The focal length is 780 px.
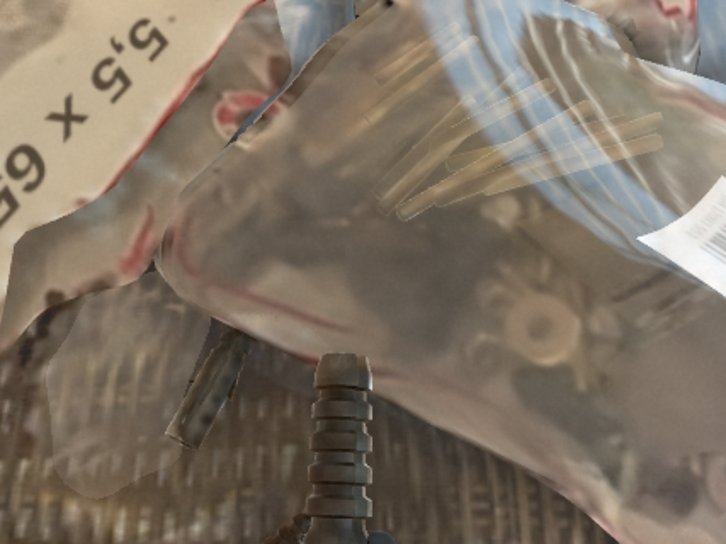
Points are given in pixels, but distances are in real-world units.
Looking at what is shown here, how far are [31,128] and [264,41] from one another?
3.27 inches

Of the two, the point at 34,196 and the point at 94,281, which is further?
the point at 94,281

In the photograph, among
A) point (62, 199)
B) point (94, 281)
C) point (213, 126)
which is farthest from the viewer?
point (213, 126)

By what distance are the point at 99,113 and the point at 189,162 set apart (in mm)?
40

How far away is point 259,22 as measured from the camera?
25.3 centimetres

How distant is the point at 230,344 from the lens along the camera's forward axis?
0.215 meters

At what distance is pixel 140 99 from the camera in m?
0.201

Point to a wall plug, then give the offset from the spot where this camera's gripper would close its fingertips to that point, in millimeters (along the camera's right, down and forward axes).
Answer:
(225, 374), offset (-33, -15, 98)

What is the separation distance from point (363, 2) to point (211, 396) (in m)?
0.153

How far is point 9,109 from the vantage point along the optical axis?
202mm

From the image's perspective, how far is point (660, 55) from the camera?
25.5cm

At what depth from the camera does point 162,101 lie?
200 millimetres

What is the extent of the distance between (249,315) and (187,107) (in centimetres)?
7.6

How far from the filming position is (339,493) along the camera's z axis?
0.365ft

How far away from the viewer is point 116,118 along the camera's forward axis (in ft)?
0.655

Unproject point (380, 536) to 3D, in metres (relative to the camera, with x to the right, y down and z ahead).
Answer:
(0.002, 0.036, 0.106)

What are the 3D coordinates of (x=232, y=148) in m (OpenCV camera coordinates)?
(-0.040, -0.037, 0.236)

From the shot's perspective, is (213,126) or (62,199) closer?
(62,199)
